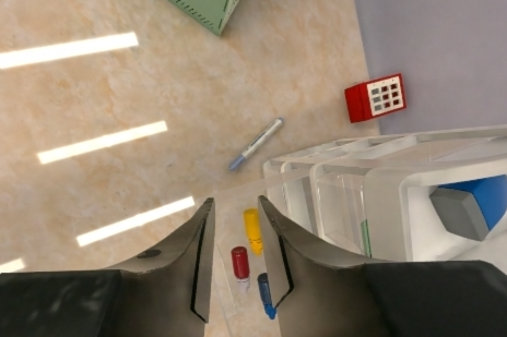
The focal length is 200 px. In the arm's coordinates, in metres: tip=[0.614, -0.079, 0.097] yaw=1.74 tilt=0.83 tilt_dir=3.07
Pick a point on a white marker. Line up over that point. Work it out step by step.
White marker: at (252, 148)
Spot straight below the gripper: (205, 170)
Offset right in the image ≈ 0.076 m
Offset up in the image ≈ 0.032 m
Image right, in the arm's axes = (cos(yaw), sin(yaw)) = (cos(1.74), sin(1.74)) = (-0.168, 0.986)
Image up, in the arm's axes = (-sin(yaw), cos(yaw)) = (-0.986, -0.168)
Move = offset right × image right + offset up × image up = 0.076 × (-0.168, 0.986) + 0.032 × (-0.986, -0.168) = (-0.044, 0.070) m
Goal = tip + move = (0.614, -0.079) + (-0.044, 0.070) = (0.570, -0.009) m
Distance to move = √((-0.044)² + 0.070²) = 0.083 m
Lined up before moving (within 0.02 m)? 0.083 ≥ 0.02, so no
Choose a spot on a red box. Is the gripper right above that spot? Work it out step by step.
Red box: at (364, 104)
Spot straight below the gripper: (205, 170)
Offset right in the image ≈ 0.275 m
Offset up in the image ≈ 0.102 m
Image right, in the arm's axes = (cos(yaw), sin(yaw)) = (cos(1.74), sin(1.74)) = (-0.168, 0.986)
Image up, in the arm's axes = (-sin(yaw), cos(yaw)) = (-0.986, -0.168)
Move = offset right × image right + offset up × image up = 0.275 × (-0.168, 0.986) + 0.102 × (-0.986, -0.168) = (-0.147, 0.254) m
Goal = tip + move = (0.614, -0.079) + (-0.147, 0.254) = (0.467, 0.175) m
Distance to move = √((-0.147)² + 0.254²) = 0.293 m
Lined up (within 0.02 m)? 0.293 ≥ 0.02, so no
